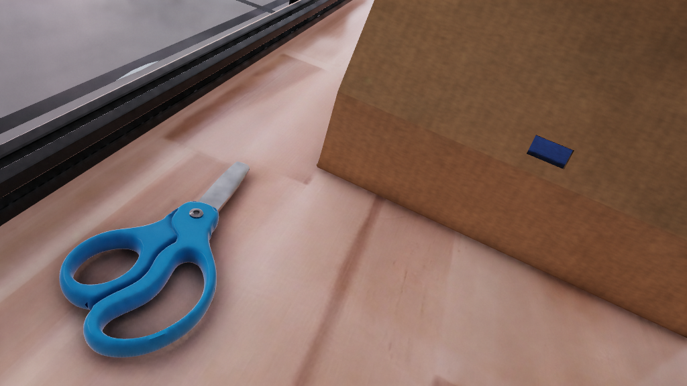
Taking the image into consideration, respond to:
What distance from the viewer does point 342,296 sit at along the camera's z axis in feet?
0.633

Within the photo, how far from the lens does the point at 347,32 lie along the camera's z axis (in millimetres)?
475

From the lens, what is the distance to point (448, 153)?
0.227 metres

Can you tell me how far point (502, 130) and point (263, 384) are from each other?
158 millimetres

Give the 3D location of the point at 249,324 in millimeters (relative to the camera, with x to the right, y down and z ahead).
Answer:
(-37, 51, 171)

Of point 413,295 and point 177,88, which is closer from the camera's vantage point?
point 413,295

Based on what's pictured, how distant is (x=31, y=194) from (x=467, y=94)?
0.203m

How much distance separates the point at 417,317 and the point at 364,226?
59 millimetres

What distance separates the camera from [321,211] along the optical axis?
23.4 cm

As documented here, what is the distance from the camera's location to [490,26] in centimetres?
21.2

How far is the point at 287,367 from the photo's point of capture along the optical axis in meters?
0.161

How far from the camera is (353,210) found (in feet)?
0.791

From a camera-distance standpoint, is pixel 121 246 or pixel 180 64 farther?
pixel 180 64

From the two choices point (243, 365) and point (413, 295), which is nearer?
point (243, 365)

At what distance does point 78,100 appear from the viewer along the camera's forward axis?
1.675m

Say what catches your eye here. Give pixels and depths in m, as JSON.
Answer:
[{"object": "blue scissors", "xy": [158, 254], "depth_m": 0.173}]

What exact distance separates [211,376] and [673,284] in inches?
8.62

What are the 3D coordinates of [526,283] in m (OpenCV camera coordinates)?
(0.096, 0.048, 0.231)
